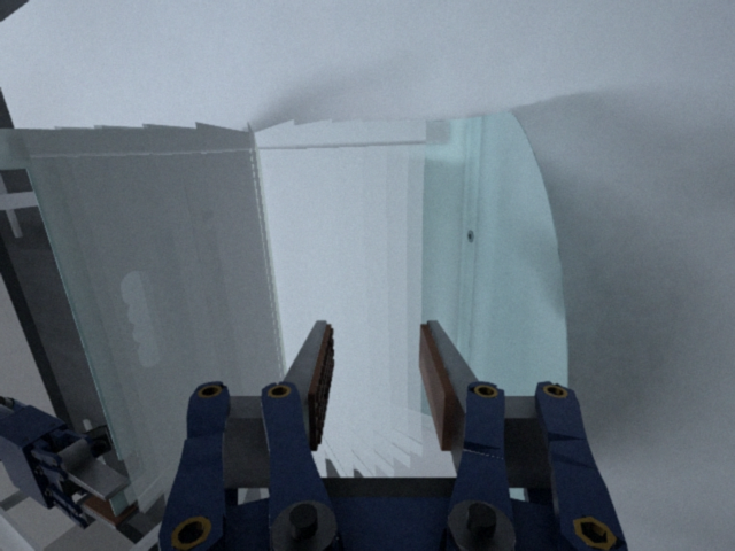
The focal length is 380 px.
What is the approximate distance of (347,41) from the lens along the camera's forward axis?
361mm

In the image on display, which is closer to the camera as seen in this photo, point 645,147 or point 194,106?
point 645,147

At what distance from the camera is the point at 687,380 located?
0.304 metres

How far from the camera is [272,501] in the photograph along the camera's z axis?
6.8cm

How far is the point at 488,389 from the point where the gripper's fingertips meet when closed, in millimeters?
67

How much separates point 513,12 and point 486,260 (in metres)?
0.188

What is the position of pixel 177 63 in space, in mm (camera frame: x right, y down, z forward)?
(-238, -266, 480)

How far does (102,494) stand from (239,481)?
338mm

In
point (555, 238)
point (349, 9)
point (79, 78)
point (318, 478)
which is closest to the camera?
point (318, 478)

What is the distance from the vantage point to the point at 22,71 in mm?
674

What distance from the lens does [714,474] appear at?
12.39 inches

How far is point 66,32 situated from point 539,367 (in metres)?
0.779

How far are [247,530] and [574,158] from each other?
32.3 centimetres

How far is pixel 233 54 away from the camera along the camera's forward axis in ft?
1.416

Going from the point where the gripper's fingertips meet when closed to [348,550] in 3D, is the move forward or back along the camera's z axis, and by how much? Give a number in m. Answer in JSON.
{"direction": "back", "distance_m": 0.100}

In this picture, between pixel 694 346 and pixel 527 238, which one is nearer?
pixel 527 238

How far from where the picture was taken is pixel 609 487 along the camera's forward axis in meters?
0.363

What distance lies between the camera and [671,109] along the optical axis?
26.1cm

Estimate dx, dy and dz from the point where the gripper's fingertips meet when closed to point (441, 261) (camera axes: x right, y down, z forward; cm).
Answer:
(6.9, -4.4, 21.4)

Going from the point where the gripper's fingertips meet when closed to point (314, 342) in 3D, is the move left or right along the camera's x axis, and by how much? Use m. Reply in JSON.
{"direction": "left", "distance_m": 0.024}

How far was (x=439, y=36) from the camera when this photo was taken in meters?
0.319

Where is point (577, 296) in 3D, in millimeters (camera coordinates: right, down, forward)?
(179, 18, 327)

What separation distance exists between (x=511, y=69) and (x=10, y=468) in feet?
2.087

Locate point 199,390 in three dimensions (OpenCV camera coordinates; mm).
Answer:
(-45, 31, 102)

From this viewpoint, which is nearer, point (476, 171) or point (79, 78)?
point (476, 171)

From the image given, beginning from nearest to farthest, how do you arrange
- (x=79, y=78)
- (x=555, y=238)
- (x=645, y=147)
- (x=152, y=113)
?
(x=555, y=238), (x=645, y=147), (x=152, y=113), (x=79, y=78)

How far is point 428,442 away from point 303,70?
0.439 meters
